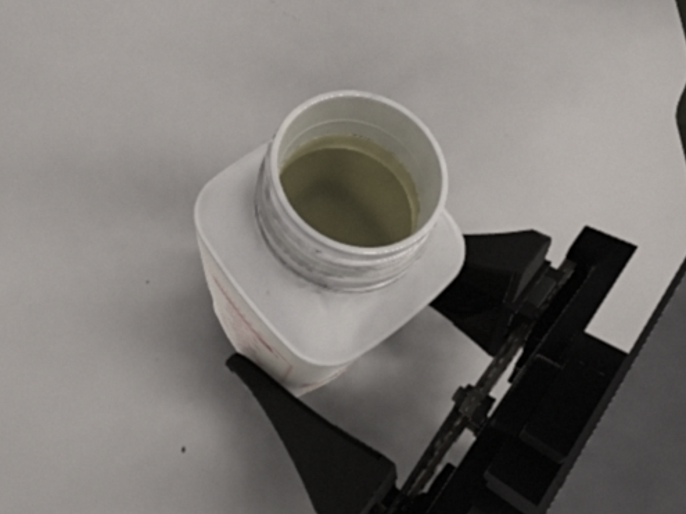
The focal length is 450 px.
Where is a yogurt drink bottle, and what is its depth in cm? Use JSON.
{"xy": [309, 197], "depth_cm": 15.2}
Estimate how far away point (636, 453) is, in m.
0.054
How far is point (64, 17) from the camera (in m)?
0.234
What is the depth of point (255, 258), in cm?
10.0
